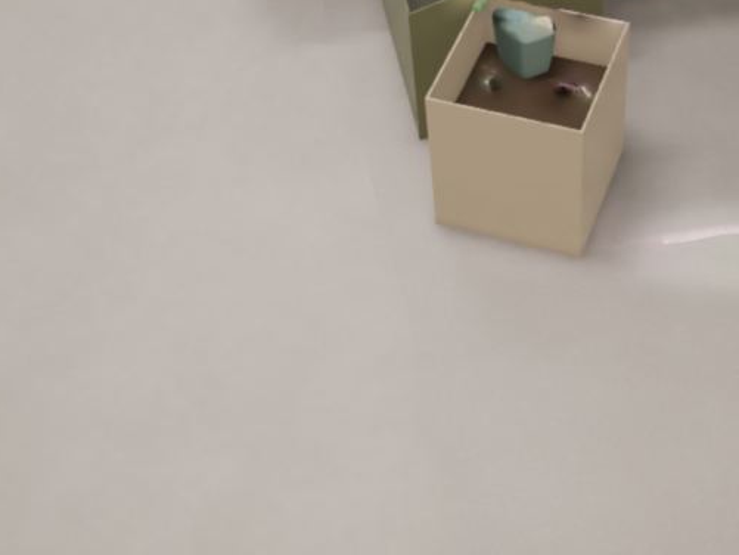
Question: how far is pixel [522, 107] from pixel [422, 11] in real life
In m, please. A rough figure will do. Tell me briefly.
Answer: Somewhere around 0.3 metres.

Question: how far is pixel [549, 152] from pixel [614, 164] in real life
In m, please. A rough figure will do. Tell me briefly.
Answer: Somewhere around 0.3 metres.

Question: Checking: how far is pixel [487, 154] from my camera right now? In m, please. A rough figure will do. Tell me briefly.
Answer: Looks like 2.6 metres.

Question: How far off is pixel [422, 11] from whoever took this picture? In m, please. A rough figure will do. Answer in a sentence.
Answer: It's 2.7 metres away.

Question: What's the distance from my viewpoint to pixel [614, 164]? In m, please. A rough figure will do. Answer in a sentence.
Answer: The depth is 2.8 metres.

